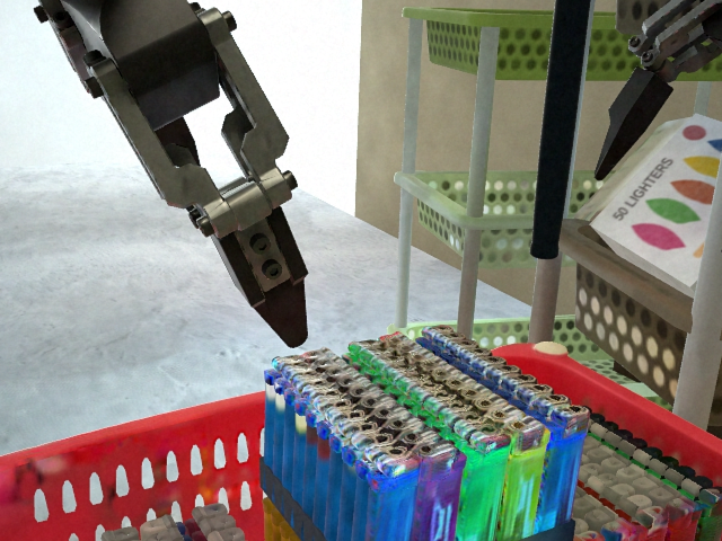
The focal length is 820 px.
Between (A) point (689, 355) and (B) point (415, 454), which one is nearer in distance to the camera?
(B) point (415, 454)

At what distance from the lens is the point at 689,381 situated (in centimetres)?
58.6

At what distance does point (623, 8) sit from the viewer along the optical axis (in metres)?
0.705

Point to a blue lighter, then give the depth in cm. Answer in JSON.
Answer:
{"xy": [398, 512], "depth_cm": 35.7}

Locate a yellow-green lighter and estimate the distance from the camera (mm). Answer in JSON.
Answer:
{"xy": [526, 490], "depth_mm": 394}

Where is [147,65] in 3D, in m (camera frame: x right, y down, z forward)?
(-0.054, -0.052, 0.204)

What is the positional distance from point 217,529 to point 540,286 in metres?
0.501

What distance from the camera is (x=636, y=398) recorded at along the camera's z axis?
58.3 cm

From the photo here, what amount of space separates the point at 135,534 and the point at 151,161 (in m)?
0.287

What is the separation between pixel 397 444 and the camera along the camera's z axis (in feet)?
1.202

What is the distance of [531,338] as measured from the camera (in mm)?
866

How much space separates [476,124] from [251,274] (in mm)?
773

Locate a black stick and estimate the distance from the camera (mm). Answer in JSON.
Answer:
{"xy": [542, 242], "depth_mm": 723}

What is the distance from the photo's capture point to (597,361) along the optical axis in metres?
1.446

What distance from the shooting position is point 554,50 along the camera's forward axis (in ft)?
2.208

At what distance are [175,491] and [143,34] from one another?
1.312 feet

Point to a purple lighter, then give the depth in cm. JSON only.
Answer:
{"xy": [432, 502], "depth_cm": 36.5}

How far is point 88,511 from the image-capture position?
509 millimetres

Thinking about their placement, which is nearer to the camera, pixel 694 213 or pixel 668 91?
pixel 668 91

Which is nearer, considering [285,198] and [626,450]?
[285,198]

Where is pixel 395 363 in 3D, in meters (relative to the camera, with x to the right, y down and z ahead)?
(0.019, 0.051, 0.447)

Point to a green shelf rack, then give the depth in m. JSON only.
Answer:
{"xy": [490, 233], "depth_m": 1.036}
